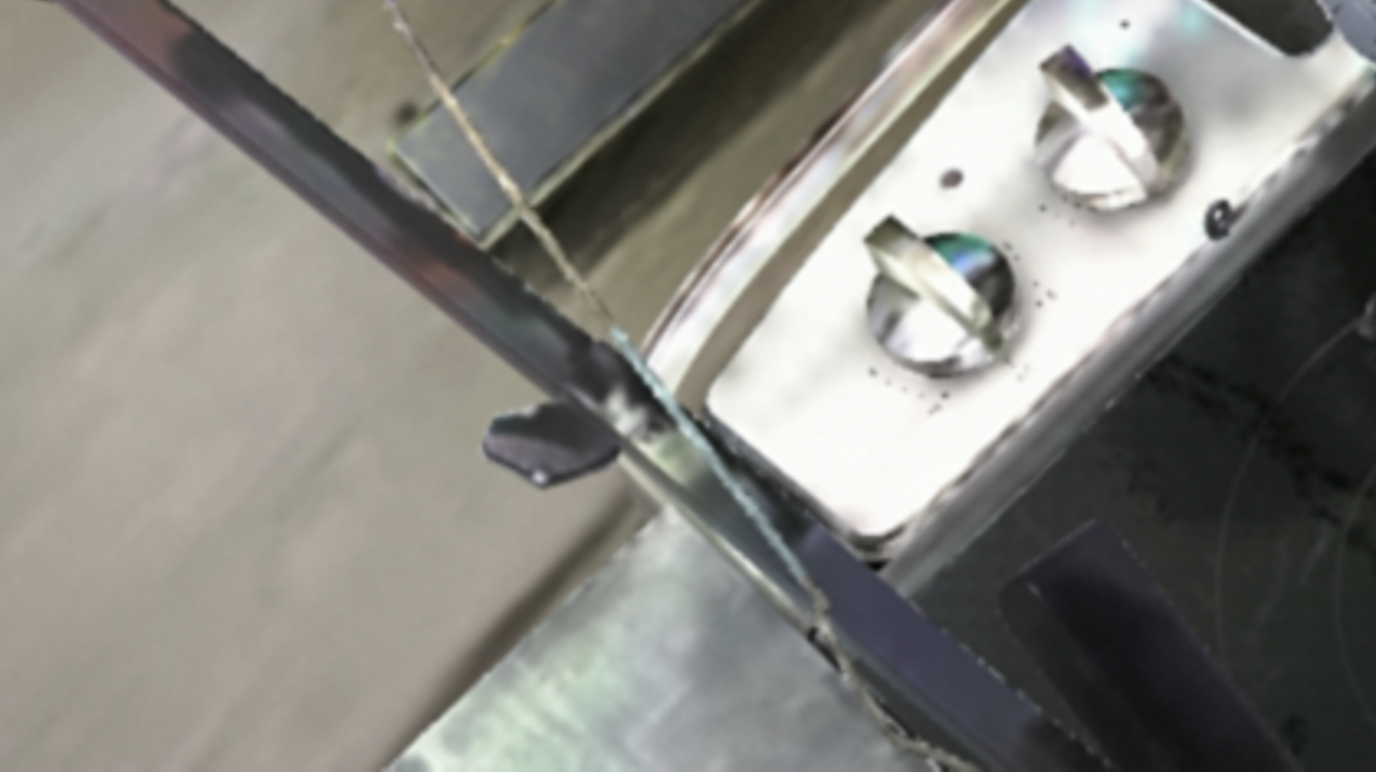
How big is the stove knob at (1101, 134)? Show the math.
Actual size ≈ 5.0 cm
Edge pixels: (1044, 113), (1179, 164)
Apparent size = √((1179 − 1044)² + (164 − 113)²) = 144 px
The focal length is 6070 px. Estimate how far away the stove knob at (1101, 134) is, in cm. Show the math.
Depth = focal length × actual size ÷ apparent size = 6070 × 5.0 ÷ 144 = 210.8 cm
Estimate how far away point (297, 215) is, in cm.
297.0
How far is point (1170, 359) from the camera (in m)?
2.009
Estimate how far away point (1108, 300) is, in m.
2.013
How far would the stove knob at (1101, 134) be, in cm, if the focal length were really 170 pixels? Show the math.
Depth = focal length × actual size ÷ apparent size = 170 × 5.0 ÷ 144 = 5.9 cm
